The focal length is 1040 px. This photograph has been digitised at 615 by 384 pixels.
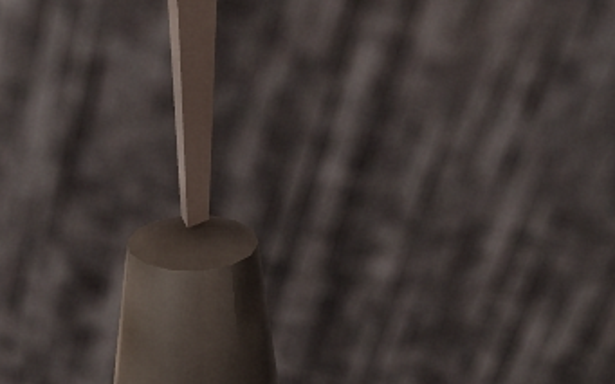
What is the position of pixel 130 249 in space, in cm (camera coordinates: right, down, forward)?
(-1.6, 0.5, 9.2)

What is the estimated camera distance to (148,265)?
90 mm

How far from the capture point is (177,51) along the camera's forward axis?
8.6 cm

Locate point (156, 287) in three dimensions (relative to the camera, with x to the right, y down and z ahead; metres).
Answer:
(-0.013, 0.008, 0.090)

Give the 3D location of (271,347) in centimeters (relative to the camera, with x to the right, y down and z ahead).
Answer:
(-0.3, 1.5, 9.8)

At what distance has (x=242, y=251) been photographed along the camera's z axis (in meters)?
0.092

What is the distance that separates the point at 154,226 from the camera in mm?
96

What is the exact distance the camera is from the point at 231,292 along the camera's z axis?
0.091m

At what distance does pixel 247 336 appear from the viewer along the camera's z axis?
9.3 cm

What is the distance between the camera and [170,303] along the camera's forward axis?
0.090 meters

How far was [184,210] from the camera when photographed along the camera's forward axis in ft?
0.302

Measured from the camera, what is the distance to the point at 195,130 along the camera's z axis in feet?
0.293
